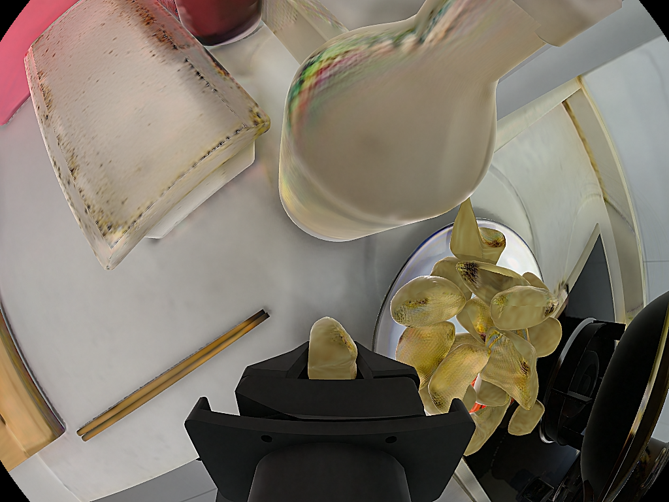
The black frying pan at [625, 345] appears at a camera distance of 16.8 cm.
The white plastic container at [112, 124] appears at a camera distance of 10.7 cm.
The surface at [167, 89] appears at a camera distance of 11.4 cm.
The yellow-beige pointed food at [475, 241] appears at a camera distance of 18.4 cm.
